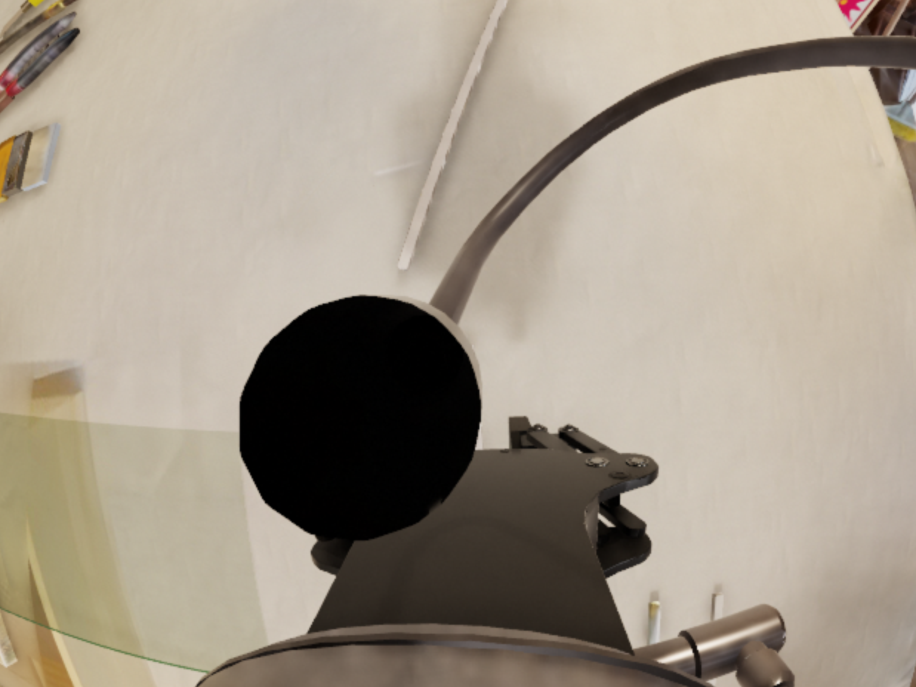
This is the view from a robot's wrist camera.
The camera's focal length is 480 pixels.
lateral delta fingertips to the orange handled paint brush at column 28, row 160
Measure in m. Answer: left 0.343
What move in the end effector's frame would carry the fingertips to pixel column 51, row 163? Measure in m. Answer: left 0.316 / up 0.160 / forward 0.061
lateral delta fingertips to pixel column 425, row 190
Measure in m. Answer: left 0.028
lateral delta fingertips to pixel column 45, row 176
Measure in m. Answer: left 0.315
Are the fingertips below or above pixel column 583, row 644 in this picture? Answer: above
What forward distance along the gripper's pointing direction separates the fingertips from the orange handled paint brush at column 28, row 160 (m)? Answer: 0.056
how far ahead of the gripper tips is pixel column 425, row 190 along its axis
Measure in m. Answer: 0.047
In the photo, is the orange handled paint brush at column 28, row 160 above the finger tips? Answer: yes
